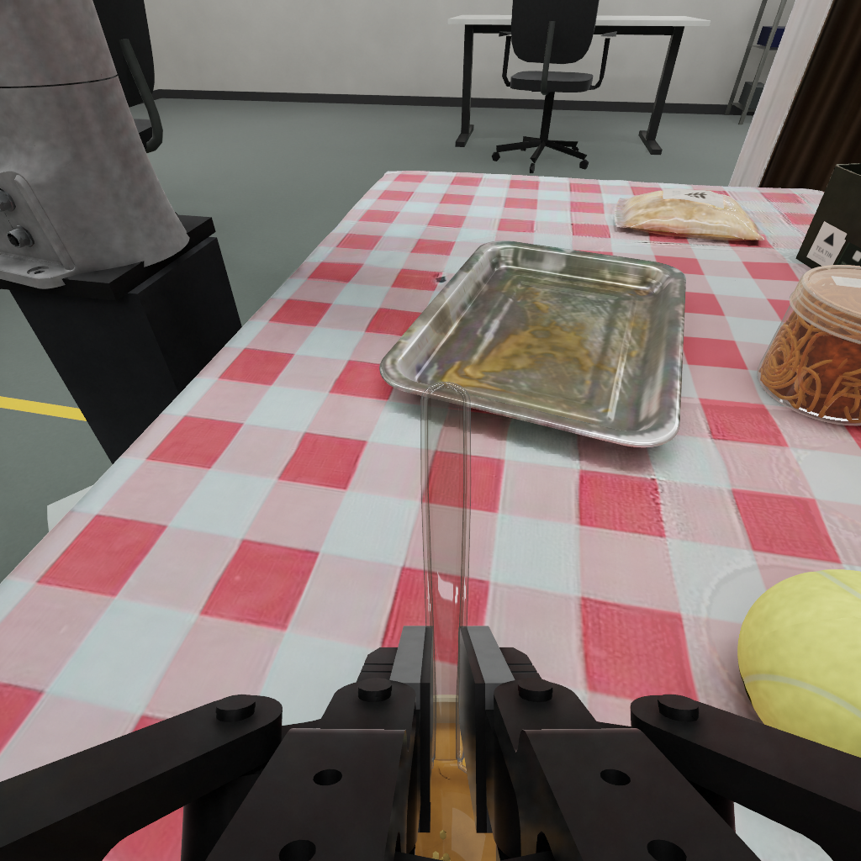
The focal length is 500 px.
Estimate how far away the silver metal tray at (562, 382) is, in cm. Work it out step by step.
Actual span ≈ 18.4 cm
Opposite edges: (431, 302), (682, 364)
Span in pixels = √((682 - 431)² + (364 - 302)²) = 259 px
Depth = focal length · actual span / span in pixels = 500 · 18.4 / 259 = 35.5 cm
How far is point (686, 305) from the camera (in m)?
0.427
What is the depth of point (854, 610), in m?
0.148
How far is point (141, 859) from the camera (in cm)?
15.4
